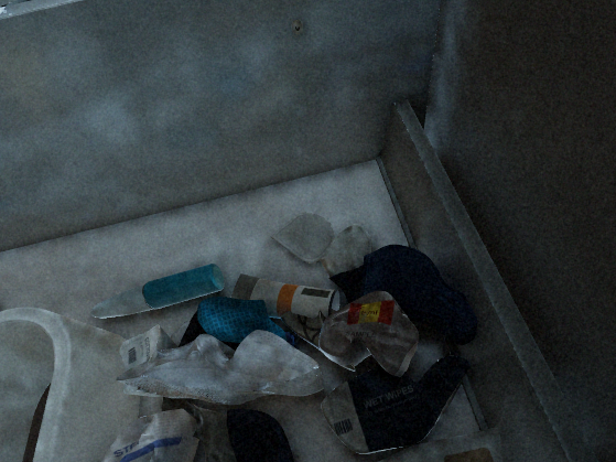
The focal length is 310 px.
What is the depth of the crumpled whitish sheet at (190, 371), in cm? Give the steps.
Physical size ~ 12.4 cm
Edges: (116, 377), (317, 361)
Apparent size = sqrt((317 - 116)**2 + (377 - 361)**2) = 202 px
Depth = focal length * physical size / apparent size = 310 * 12.4 / 202 = 19.0 cm
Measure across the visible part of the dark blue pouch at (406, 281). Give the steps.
Physical size ~ 9.6 cm
Edges: (363, 261), (475, 315)
Apparent size = sqrt((475 - 363)**2 + (315 - 261)**2) = 124 px
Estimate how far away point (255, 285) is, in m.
0.27
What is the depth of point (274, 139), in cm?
30.5
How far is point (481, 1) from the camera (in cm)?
20.1
